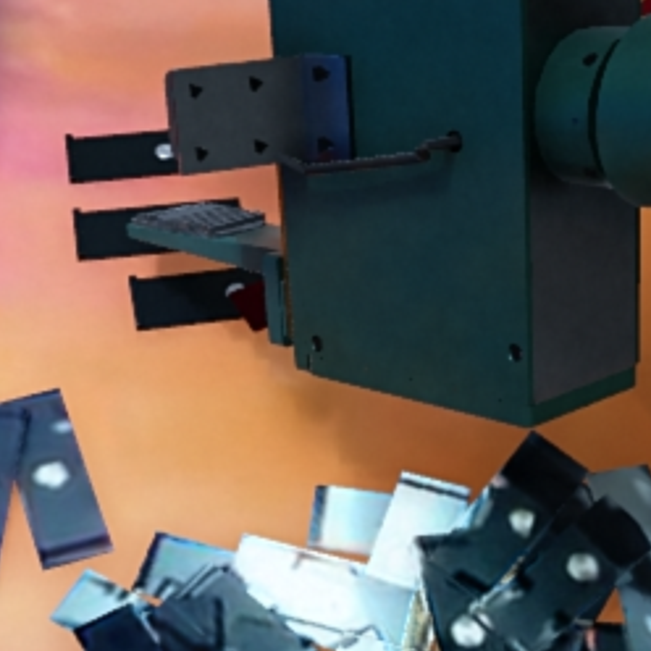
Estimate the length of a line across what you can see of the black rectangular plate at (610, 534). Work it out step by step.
Physical size ≈ 2.1 cm
Edge pixels: (541, 549), (590, 603)
Size in pixels = √((590 - 541)² + (603 - 549)²) = 73 px
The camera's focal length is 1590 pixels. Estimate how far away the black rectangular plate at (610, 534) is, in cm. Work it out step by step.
Distance from the camera = focal length · physical size / size in pixels = 1590 · 2.1 / 73 = 45.7 cm
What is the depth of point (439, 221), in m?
0.394
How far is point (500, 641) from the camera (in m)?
0.449
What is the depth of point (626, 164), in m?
0.348
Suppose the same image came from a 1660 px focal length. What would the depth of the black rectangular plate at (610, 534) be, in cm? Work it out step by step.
Distance from the camera = focal length · physical size / size in pixels = 1660 · 2.1 / 73 = 47.8 cm
